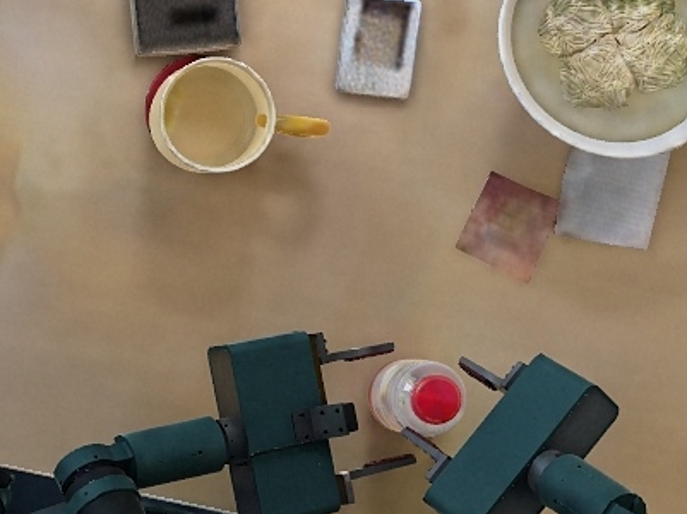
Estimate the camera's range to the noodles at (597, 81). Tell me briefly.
4.45 m or so.
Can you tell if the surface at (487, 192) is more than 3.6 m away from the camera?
Yep.
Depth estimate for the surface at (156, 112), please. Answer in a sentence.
It's about 4.41 m away.
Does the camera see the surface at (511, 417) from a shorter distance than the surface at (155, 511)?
Yep.
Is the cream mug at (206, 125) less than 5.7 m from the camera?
Yep.
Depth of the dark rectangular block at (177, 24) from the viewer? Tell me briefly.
Maybe 4.46 m.
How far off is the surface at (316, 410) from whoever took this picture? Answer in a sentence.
The camera is 4.35 m from the surface at (316, 410).
